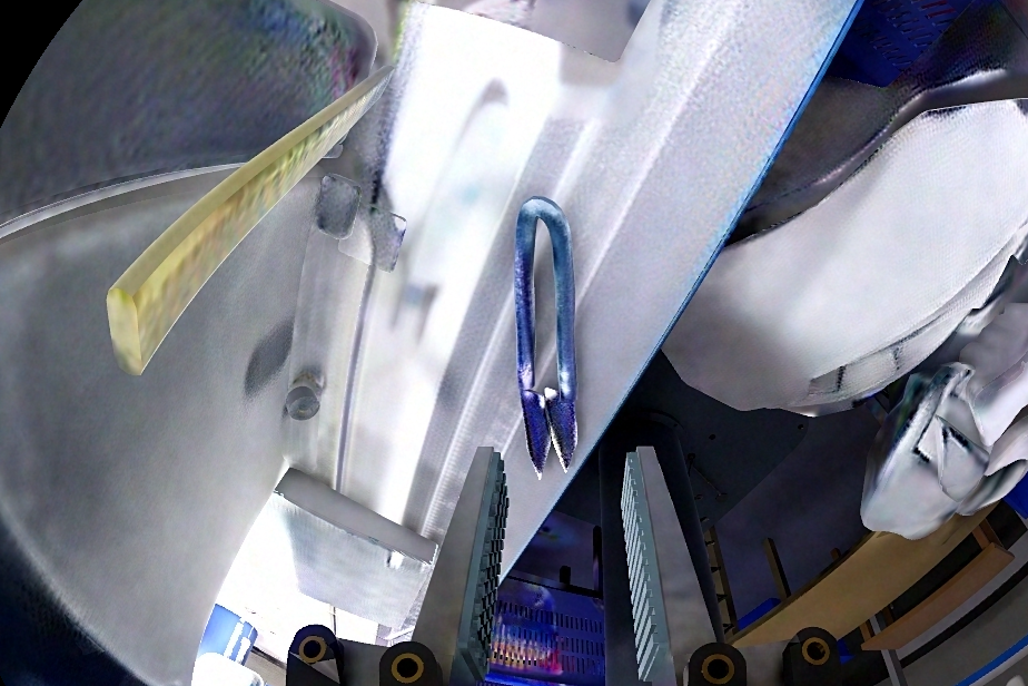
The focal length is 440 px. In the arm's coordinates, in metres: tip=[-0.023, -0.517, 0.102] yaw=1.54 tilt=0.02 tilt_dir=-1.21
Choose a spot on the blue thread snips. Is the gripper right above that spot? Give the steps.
Blue thread snips: pixel (564, 333)
Going straight down, the gripper lands at: (569, 380)
Offset right in the picture: about -0.003 m
Offset up in the picture: about 0.022 m
Picture right, in the arm's axes = (cos(yaw), sin(yaw)) = (cos(1.54), sin(1.54)) = (0.031, 1.000)
Picture up, in the arm's axes = (-sin(yaw), cos(yaw)) = (-1.000, 0.031)
Move = offset right * picture right + offset up * picture up = -0.003 * (0.031, 1.000) + 0.022 * (-1.000, 0.031) = (-0.022, -0.002) m
New position = tip + move = (-0.023, -0.517) + (-0.022, -0.002) = (-0.045, -0.519) m
Distance to move = sqrt((-0.022)^2 + (-0.002)^2) = 0.022 m
Lined up (within 0.02 m)? 0.022 >= 0.02, so no
